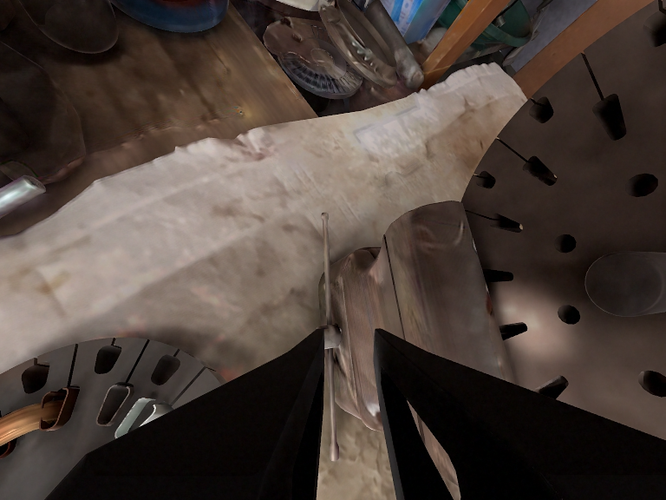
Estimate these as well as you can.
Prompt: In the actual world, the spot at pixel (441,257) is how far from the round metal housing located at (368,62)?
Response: The distance is about 40.6 cm.

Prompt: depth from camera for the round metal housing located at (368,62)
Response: About 39.6 cm.

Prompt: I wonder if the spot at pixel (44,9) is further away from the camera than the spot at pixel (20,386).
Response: yes

